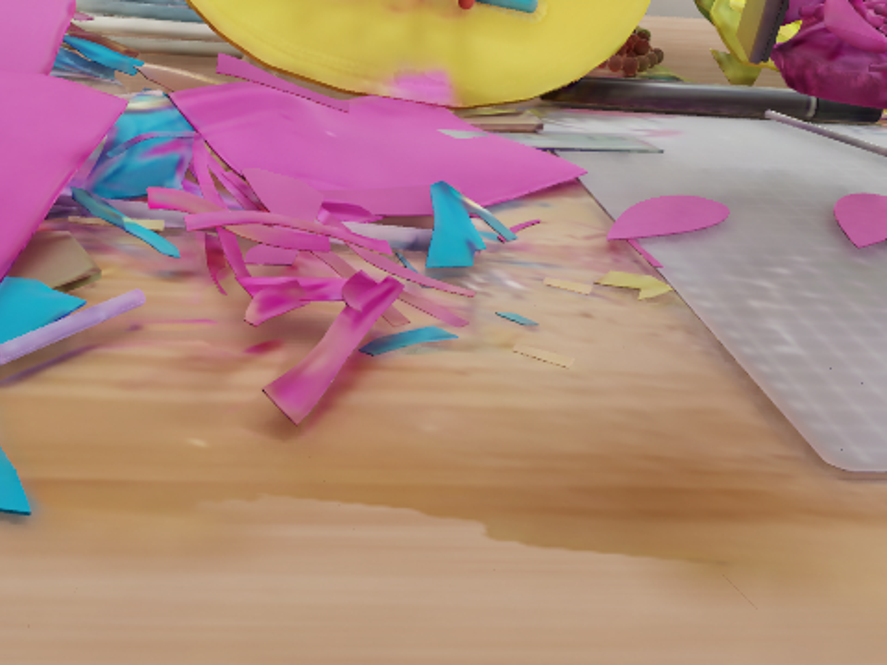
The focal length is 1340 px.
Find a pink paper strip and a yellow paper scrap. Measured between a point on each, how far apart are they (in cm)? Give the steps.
Pink paper strip: at (305, 383), depth ~ 29.4 cm
Yellow paper scrap: at (610, 278), depth ~ 38.2 cm
Offset across the image ~ 9.2 cm
Depth offset = 38.2 - 29.4 = 8.8 cm
Distance = sqrt(offset across the image**2 + depth offset**2) = sqrt(9.2**2 + 8.8**2) = 12.7 cm
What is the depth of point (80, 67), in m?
0.508
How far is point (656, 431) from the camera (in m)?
0.302
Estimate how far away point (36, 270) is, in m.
0.354
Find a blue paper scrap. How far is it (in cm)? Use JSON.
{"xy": [448, 248], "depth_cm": 38.0}
